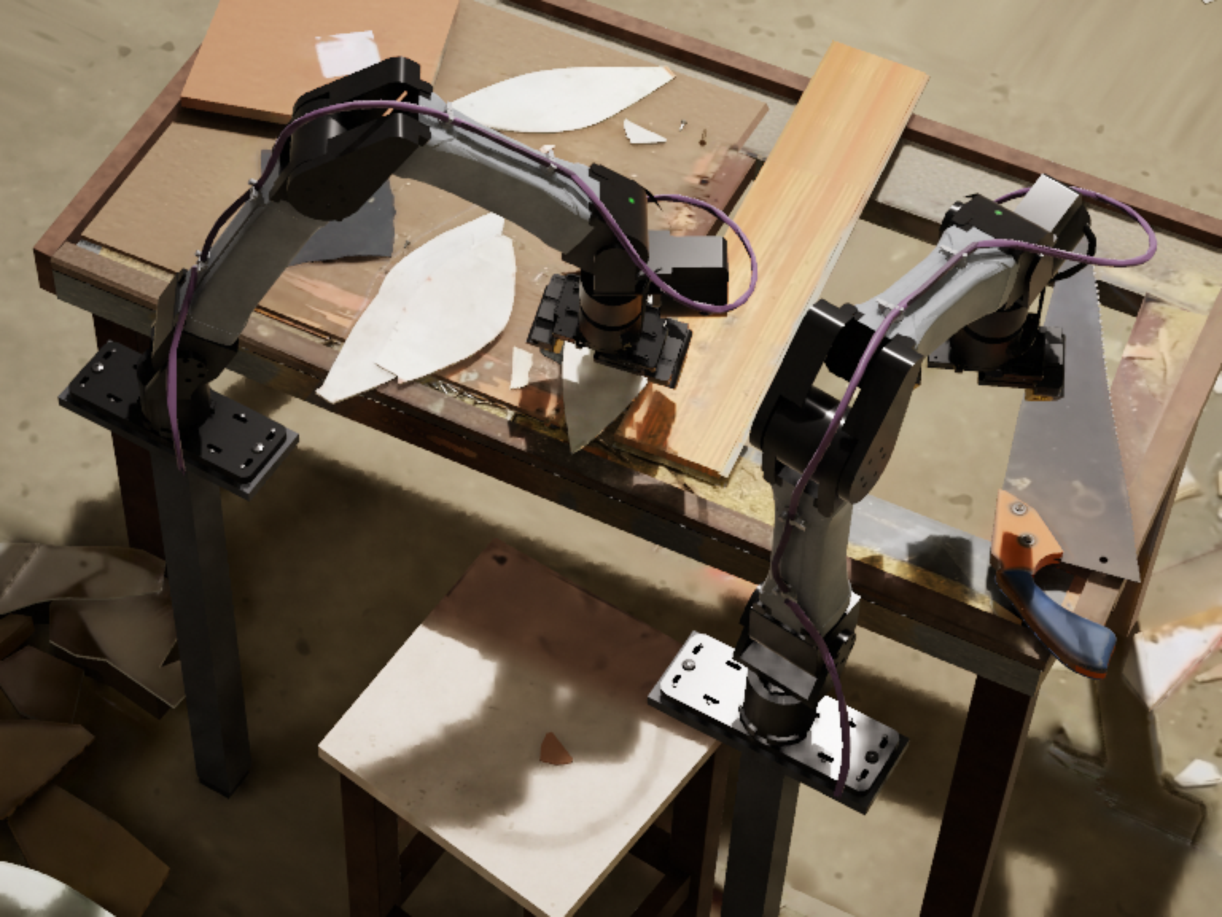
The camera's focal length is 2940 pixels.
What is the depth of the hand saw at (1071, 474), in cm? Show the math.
Physical span ≈ 11.1 cm
Edges: (1004, 483), (1123, 468)
Span in the image = √((1123 - 1004)² + (483 - 468)²) = 120 px
Depth = focal length × physical span / span in the image = 2940 × 11.1 / 120 = 271.9 cm
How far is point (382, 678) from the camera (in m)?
2.72
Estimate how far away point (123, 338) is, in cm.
292.8
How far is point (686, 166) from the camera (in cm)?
289.8
